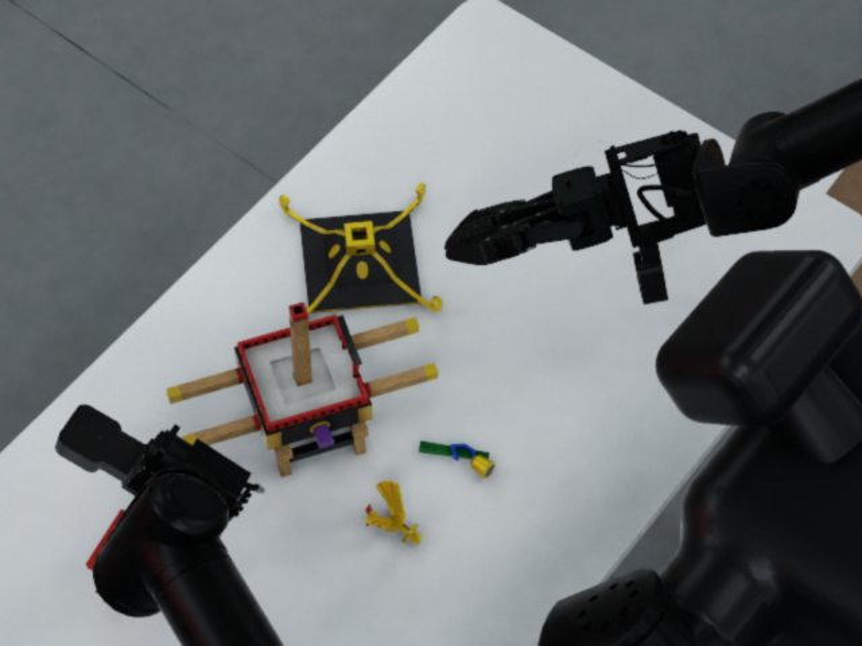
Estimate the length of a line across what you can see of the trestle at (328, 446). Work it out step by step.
Real span ≈ 9.9 cm
Endpoints: (277, 462), (366, 436)
Span in the image = sqrt((366 - 277)^2 + (462 - 436)^2) = 93 px
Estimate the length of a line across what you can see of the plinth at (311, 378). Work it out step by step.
Real span ≈ 12.5 cm
Endpoints: (249, 397), (360, 364)
Span in the image = sqrt((360 - 249)^2 + (397 - 364)^2) = 116 px
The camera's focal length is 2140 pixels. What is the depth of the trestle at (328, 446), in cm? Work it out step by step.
Depth = focal length * real span / span in the image = 2140 * 9.9 / 93 = 227.8 cm
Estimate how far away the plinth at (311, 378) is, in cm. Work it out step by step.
Depth = focal length * real span / span in the image = 2140 * 12.5 / 116 = 230.6 cm
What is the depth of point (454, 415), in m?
2.35
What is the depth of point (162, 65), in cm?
363.6
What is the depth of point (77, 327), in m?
3.34
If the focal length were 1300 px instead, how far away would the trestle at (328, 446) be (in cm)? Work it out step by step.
Depth = focal length * real span / span in the image = 1300 * 9.9 / 93 = 138.4 cm
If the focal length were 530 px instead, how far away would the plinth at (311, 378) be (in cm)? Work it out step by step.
Depth = focal length * real span / span in the image = 530 * 12.5 / 116 = 57.1 cm
